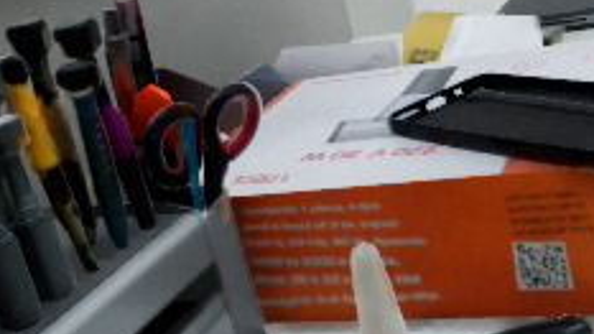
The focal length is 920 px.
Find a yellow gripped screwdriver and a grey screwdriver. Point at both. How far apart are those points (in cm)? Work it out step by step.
Yellow gripped screwdriver: at (44, 164), depth ≈ 34.6 cm
Grey screwdriver: at (8, 297), depth ≈ 32.4 cm
Gap in the image plane ≈ 4.7 cm
Depth gap = 34.6 - 32.4 = 2.2 cm
Straight-line distance = √(gap in the image plane² + depth gap²) = √(4.7² + 2.2²) = 5.2 cm
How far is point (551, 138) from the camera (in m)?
0.43
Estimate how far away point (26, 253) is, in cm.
34.0
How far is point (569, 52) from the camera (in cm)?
57.5
